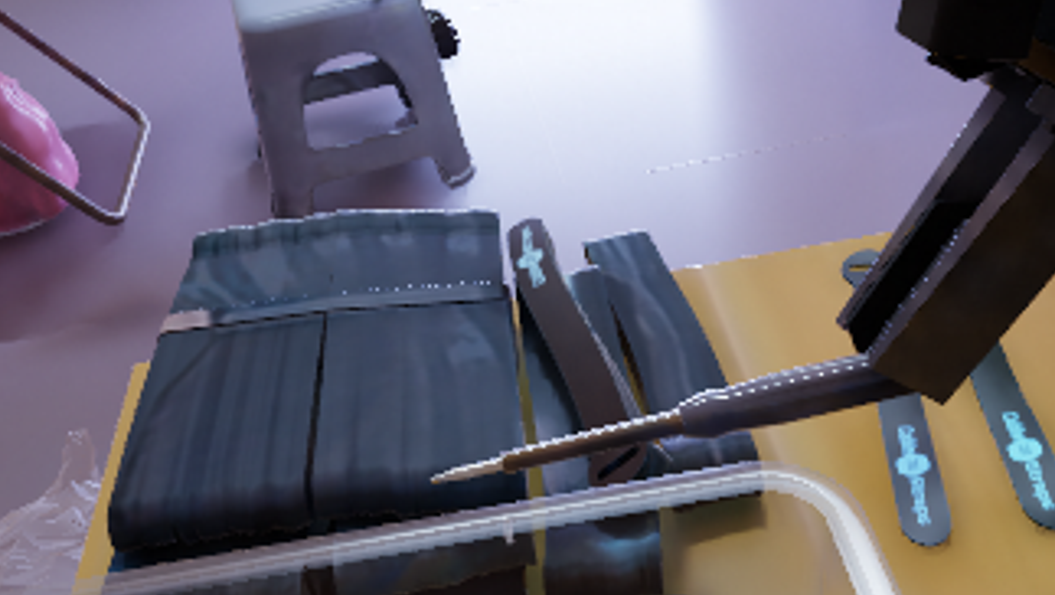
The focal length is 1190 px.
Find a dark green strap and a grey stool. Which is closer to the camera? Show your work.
Dark green strap: at (1027, 452), depth ≈ 48.0 cm
Grey stool: at (364, 4), depth ≈ 163.7 cm
Comparison: 48.0 < 163.7
Closer: dark green strap
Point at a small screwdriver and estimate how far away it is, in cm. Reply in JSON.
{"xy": [801, 403], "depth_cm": 29.8}
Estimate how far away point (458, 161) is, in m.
1.784
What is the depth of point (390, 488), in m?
0.424
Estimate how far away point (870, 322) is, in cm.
30.8
